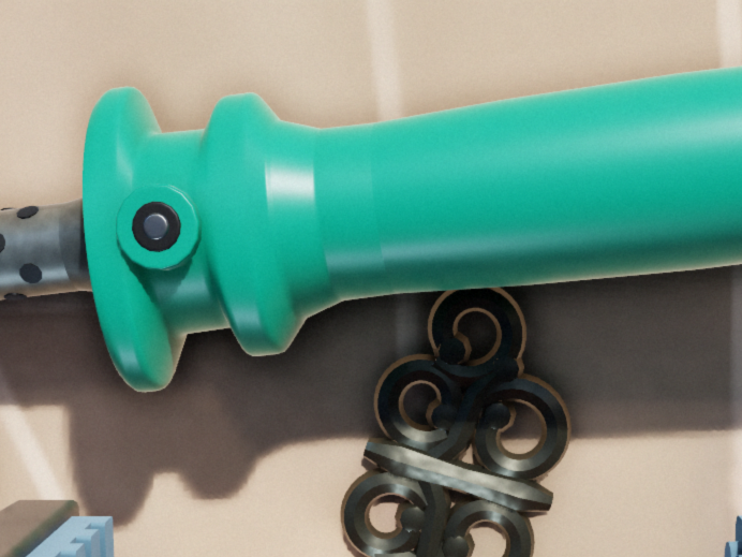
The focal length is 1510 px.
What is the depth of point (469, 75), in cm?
17.4
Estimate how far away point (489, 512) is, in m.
0.180
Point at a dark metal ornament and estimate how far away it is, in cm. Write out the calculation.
Pixel: (505, 498)
Opposite edges: (366, 443), (553, 499)
Size in pixels = √((553 − 366)² + (499 − 443)²) = 195 px
Physical size ≈ 2.3 cm
Distance from the camera = focal length × physical size / size in pixels = 1510 × 2.3 / 195 = 17.8 cm
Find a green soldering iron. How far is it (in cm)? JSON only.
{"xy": [294, 199], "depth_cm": 15.4}
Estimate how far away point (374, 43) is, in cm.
17.4
